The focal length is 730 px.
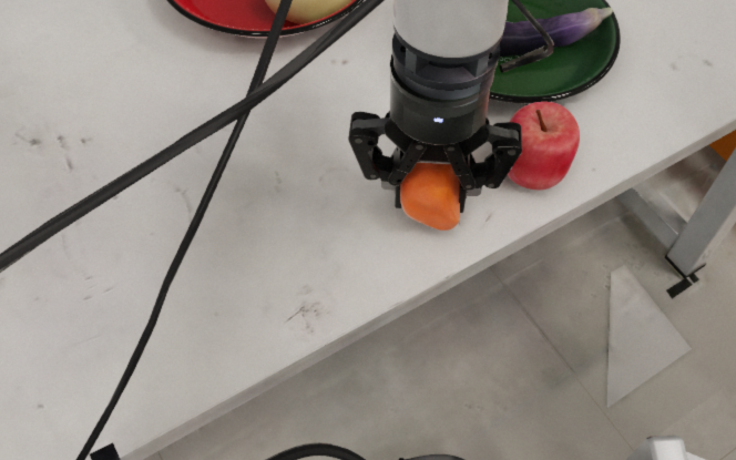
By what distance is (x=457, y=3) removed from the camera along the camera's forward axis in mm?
435

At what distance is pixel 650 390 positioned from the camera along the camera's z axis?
1.135 meters

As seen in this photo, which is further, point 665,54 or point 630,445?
point 630,445

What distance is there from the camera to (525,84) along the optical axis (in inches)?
29.96

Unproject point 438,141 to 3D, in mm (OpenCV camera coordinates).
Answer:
(53, -66, 540)

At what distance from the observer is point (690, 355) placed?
3.824 ft

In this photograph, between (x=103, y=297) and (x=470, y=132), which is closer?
(x=470, y=132)

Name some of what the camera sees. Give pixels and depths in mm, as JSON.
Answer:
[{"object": "paper scrap", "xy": [630, 315], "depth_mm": 1205}, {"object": "purple eggplant", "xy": [572, 31], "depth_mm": 770}]

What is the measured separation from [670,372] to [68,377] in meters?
0.916

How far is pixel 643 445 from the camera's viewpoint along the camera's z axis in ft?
0.830

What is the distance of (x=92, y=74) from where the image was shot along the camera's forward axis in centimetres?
78.0

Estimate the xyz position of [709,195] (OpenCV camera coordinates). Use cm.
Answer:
(53.5, -5.4, 110.4)

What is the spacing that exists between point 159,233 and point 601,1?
525 millimetres

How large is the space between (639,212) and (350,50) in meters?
0.732

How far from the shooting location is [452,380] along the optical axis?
1155mm

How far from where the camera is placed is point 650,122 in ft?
2.408

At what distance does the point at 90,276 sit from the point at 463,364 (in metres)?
0.673
